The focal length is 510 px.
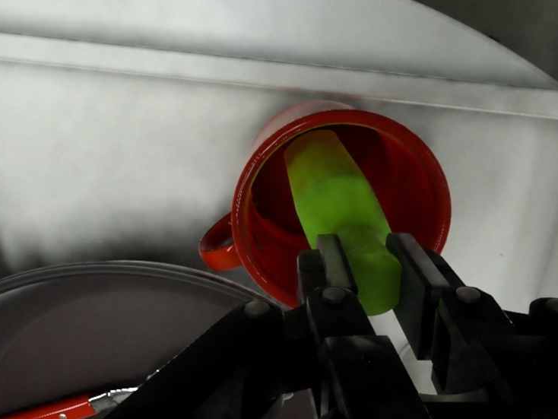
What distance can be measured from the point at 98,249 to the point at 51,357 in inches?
3.19

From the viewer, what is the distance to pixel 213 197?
290 mm

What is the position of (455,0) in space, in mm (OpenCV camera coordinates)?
(325, -387, 952)

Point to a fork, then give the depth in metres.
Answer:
(90, 406), 0.313 metres

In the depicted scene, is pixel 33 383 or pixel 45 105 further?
pixel 33 383

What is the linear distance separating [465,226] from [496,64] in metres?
0.091

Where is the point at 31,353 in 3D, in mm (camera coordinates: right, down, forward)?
(-157, 91, 315)

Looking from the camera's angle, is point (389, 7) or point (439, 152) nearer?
point (389, 7)

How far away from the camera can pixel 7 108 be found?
0.877 feet

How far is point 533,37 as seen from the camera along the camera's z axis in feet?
3.221

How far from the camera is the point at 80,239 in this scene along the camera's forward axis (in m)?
0.295

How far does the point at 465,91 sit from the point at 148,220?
183mm

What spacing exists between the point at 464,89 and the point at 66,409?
0.294 meters

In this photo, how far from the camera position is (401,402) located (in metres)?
0.082

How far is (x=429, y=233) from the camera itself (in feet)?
0.731

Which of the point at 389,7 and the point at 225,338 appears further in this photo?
the point at 389,7

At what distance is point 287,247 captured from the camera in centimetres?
27.3

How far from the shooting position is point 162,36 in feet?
0.866
